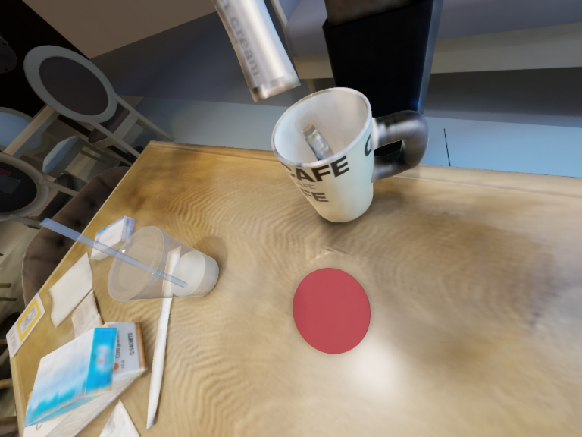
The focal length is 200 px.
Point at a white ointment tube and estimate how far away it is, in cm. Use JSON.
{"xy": [254, 52], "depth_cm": 12.0}
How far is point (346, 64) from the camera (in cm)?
35.9
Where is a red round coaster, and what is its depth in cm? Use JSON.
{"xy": [319, 309], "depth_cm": 22.9}
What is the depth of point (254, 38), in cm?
11.4
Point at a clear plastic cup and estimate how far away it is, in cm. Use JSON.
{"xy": [167, 273], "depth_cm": 22.8}
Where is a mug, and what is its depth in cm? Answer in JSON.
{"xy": [331, 187], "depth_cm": 18.4}
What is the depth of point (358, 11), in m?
0.296
